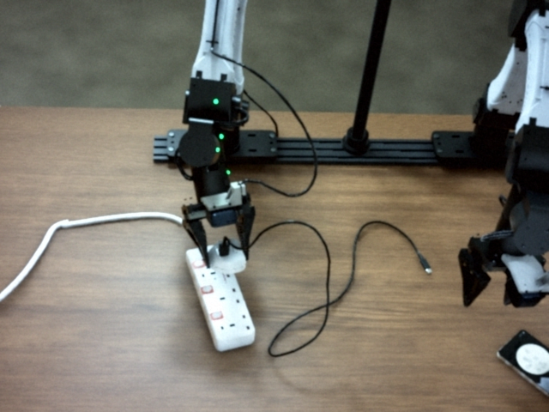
The distance separating the black charger cable seen at (284, 222) and the phone seen at (518, 349) is roughly 1.5 feet.
Along the camera's viewing axis, the phone seen at (518, 349) is 5.0 feet out.
The vector from the white power strip seen at (226, 316) to the surface at (461, 372) has a length of 1.2 feet.
The camera is separated from the surface at (84, 195) by 5.6 feet.
Looking through the camera, the white power strip seen at (226, 316) is about 5.0 feet away.
